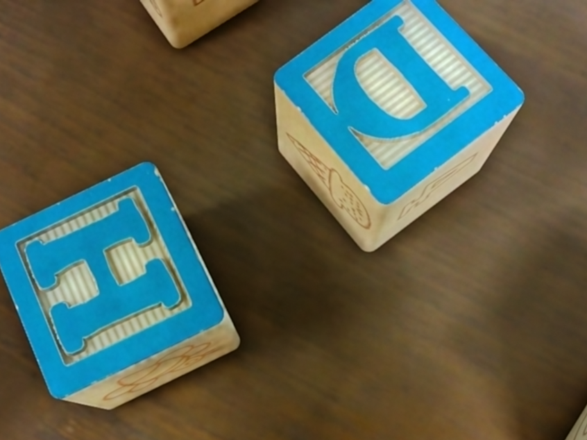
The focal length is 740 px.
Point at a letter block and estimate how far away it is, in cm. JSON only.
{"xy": [394, 139], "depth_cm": 11.7}
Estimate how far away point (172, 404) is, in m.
0.140
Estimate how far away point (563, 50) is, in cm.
15.0
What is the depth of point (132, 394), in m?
0.136
